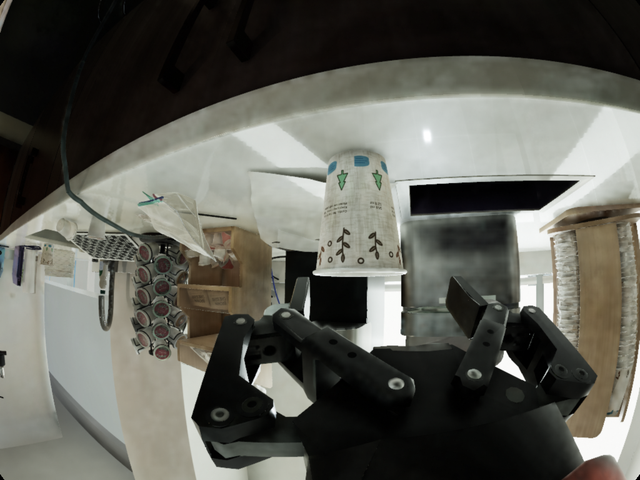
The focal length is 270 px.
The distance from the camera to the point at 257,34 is 246 millimetres.
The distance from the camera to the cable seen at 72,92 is 279 millimetres.
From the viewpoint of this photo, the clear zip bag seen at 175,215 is 287 millimetres away.
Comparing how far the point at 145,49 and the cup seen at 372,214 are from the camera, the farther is the point at 145,49.
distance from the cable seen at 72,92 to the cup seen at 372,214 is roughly 519 millimetres
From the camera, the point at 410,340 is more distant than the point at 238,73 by 335 millimetres.
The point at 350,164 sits 242 millimetres from the camera.
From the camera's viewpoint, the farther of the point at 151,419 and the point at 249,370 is the point at 151,419.
